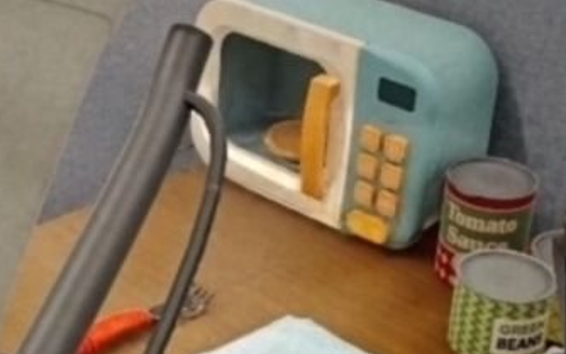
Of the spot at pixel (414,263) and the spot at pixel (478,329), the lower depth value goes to the spot at pixel (478,329).
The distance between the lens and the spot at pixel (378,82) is 0.88 m.
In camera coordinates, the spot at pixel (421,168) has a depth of 0.89 m.
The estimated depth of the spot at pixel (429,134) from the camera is 0.87 m.
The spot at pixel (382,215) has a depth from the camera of 0.92 m.
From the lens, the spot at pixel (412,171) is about 0.89 m away.
